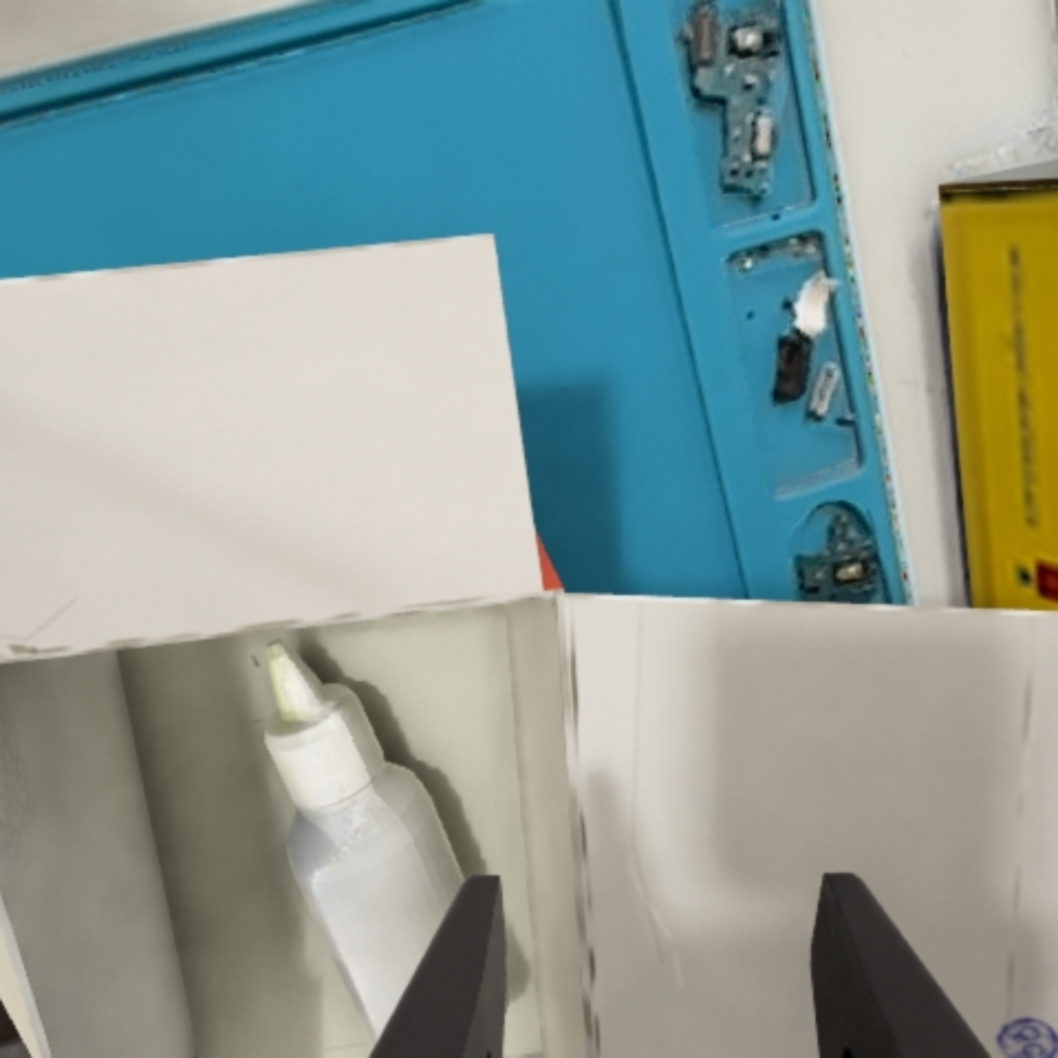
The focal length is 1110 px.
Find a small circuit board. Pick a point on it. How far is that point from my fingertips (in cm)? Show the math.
Where the fingertips would meet: at (660, 911), depth ~ 11.0 cm
Small circuit board: at (750, 65), depth ~ 24.2 cm
Ahead = object depth - fingertip depth = 24.2 - 11.0 = 13.2 cm
Right of the fingertips ~ 2.6 cm
Down from the fingertips ~ -13.9 cm
Straight-line distance = sqrt(ahead**2 + right**2 + down**2) = sqrt(13.2**2 + 2.6**2 + (-13.9)**2) = 19.3 cm
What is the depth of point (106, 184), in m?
0.23
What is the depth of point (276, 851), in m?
0.28
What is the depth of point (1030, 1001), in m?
0.17
